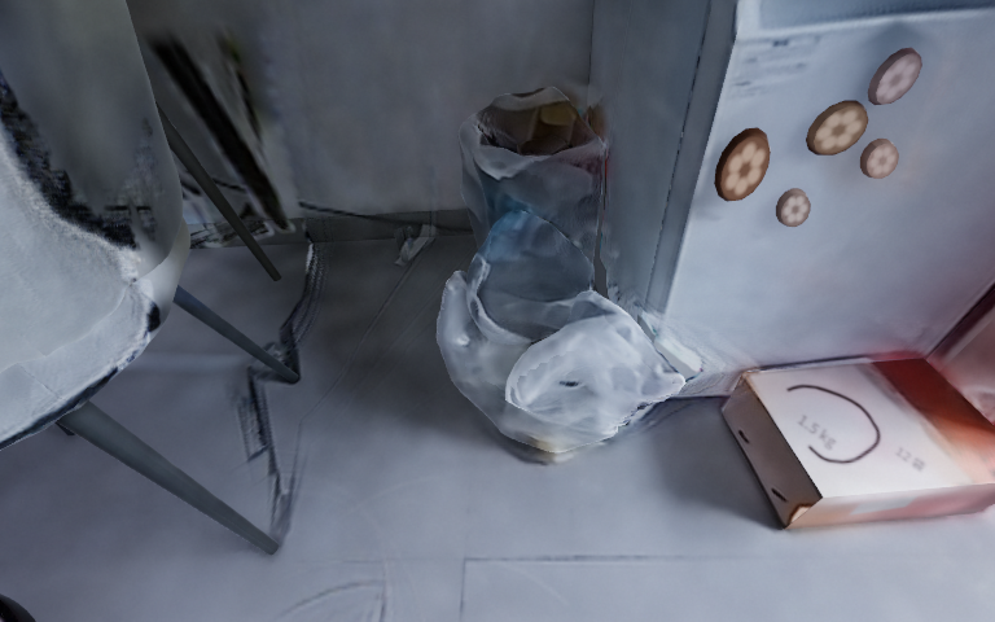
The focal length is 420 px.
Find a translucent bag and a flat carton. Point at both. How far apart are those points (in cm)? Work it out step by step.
Translucent bag: pixel (578, 386), depth ≈ 55.9 cm
Flat carton: pixel (933, 445), depth ≈ 53.4 cm
Difference across the image ≈ 45.3 cm
Depth difference = 55.9 - 53.4 = 2.5 cm
Distance = √(difference across the image² + depth difference²) = √(45.3² + 2.5²) = 45.4 cm
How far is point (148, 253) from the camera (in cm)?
42.2
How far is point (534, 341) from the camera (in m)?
0.673
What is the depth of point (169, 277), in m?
0.457
